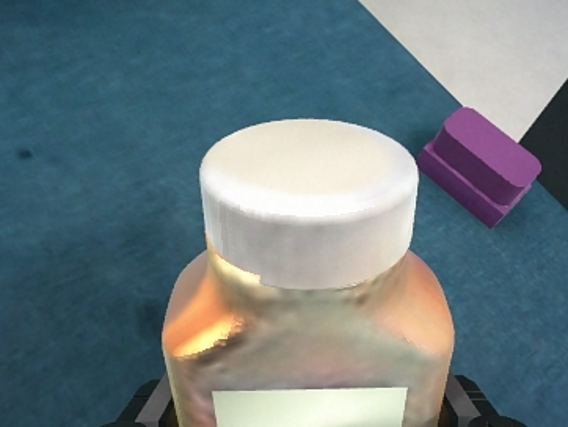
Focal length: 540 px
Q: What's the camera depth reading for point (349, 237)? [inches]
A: About 3.4 inches from the camera.
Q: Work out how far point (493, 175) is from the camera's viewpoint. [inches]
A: 11.6 inches or so.
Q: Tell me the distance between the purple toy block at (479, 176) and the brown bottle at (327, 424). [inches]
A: It's about 8.9 inches.
